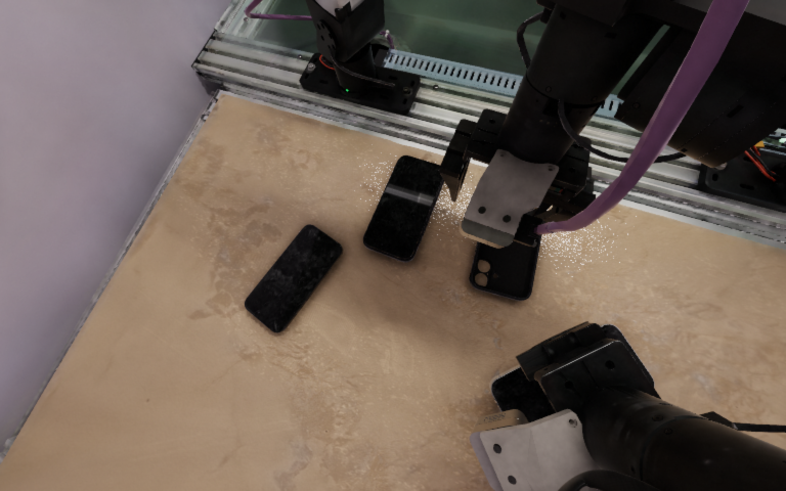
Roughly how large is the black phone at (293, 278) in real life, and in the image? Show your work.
True size ≈ 14.7 cm
Opposite edges: (260, 321), (328, 235)
Size in pixels = √((328 − 260)² + (321 − 235)²) = 110 px
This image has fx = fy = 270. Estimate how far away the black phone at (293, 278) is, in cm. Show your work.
Depth = focal length × true size / size in pixels = 270 × 14.7 / 110 = 36.1 cm
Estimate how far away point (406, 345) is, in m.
0.343
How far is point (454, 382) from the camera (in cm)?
32.7
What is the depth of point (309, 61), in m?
0.465
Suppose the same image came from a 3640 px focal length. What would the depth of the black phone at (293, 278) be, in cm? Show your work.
Depth = focal length × true size / size in pixels = 3640 × 14.7 / 110 = 486.4 cm
